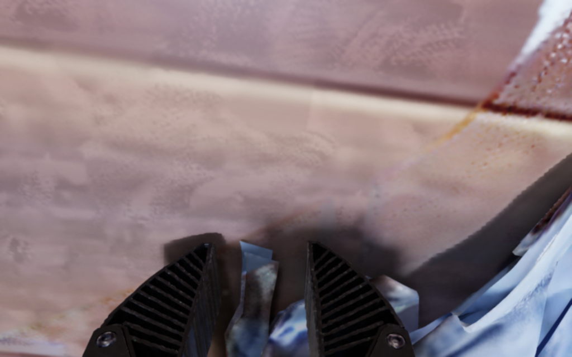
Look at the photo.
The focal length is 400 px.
Please give distance of the narrow denim offcut at x=260, y=269 from pixel x=557, y=239. I need it in mm. Say it as you would aloud.
Answer:
one hundred three millimetres
At what distance from the camera does the narrow denim offcut at x=260, y=269 appear? I need it in mm. Say it as you would aloud.
Answer:
one hundred sixty-one millimetres
Does pixel x=539, y=51 fall at a range of less than 56 millimetres from the camera? True or false?
Answer:
false
the depth at pixel x=56, y=299? I need it in mm. Say it as you would aloud.
Answer:
one hundred seventy-five millimetres
What depth would a depth sensor at the camera report for pixel x=12, y=355? I need it in mm. Say it as you would aloud.
Answer:
one hundred ninety-one millimetres
Taking depth into account, what's the distance between pixel x=56, y=299 and pixel x=12, y=355? I need it in mm. Say it as you would aloud.
Answer:
forty-six millimetres
Looking at this photo, what's the depth of pixel x=519, y=88? I need it in mm. Say it as you would aloud.
Answer:
one hundred thirty-three millimetres
What is the depth value of pixel x=544, y=83? I need it in mm. Say it as you would aloud.
Answer:
one hundred thirty-three millimetres
